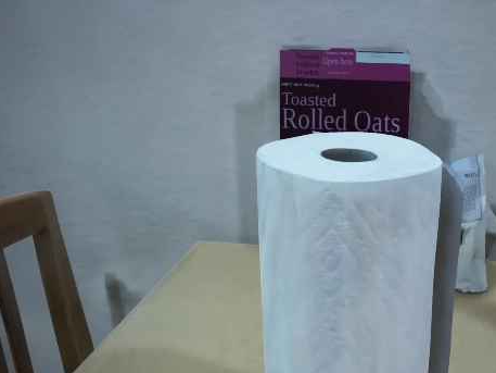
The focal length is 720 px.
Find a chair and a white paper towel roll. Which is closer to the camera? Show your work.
Chair: pixel (68, 310), depth: about 110.1 cm
White paper towel roll: pixel (327, 210), depth: about 48.7 cm
Depths: 48.7 < 110.1
Closer: white paper towel roll
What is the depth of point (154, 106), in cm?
113.3
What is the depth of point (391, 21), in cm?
105.6
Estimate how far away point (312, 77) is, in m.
1.027
